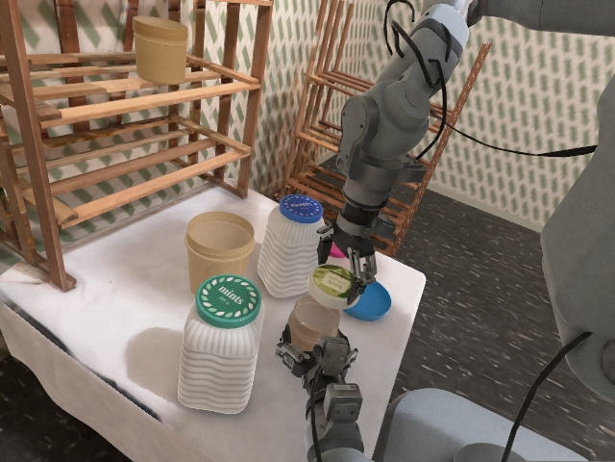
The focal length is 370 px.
Q1. What's the camera depth reading for the wooden shelf rack at (10,41)?
A1. 45.6 cm

Q2. How far do you reckon the white ribbed jar at (222,366) is from the wooden shelf rack at (10,41)?
A2. 49.0 cm

Q3. Where along the depth axis is the green jar lid at (229,292), counting from the camera?
A3. 49.9 cm

